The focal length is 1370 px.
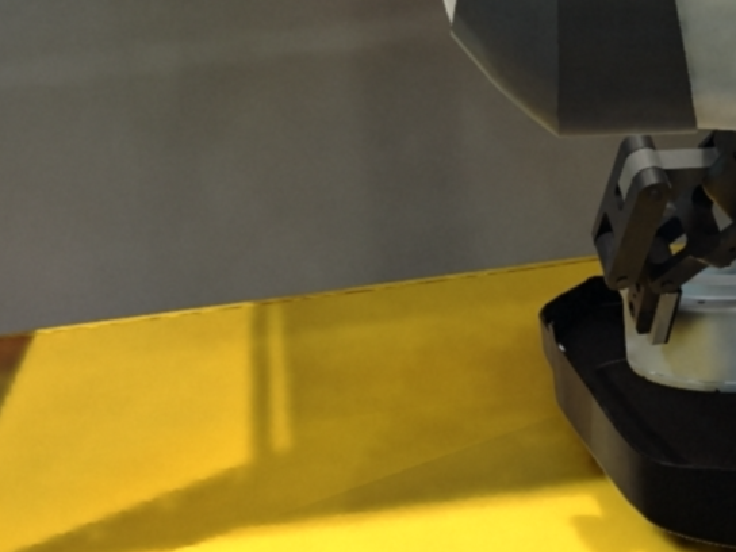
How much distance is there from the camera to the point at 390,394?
30.67 inches

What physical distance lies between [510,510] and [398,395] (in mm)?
164

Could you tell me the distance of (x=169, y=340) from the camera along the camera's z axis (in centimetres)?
92.0

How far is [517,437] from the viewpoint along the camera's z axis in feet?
2.300

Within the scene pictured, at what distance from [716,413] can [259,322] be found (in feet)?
1.151

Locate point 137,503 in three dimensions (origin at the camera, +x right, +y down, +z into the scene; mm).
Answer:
(-114, 113, 673)

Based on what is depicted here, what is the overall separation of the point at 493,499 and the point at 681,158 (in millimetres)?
214

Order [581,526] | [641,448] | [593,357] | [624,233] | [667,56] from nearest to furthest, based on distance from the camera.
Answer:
[667,56]
[624,233]
[581,526]
[641,448]
[593,357]

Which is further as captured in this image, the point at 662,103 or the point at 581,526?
the point at 581,526

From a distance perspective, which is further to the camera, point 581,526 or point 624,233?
point 581,526

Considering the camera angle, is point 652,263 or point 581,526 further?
point 581,526

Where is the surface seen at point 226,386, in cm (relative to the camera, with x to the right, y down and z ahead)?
(-8.5, 6.6, 82.2)

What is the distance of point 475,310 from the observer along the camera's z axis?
908 millimetres

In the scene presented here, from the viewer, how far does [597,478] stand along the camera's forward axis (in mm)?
646

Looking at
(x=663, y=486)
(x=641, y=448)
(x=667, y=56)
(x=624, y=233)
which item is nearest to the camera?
(x=667, y=56)

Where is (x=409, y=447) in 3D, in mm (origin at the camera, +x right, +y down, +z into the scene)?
(21, 88, 704)

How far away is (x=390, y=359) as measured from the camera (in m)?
0.836

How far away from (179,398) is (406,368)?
0.136 m

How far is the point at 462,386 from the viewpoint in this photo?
0.779 metres

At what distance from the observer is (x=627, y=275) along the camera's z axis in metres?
0.515

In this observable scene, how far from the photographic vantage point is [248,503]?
660 mm

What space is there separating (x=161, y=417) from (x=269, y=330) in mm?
149

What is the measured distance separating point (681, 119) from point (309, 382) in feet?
1.727
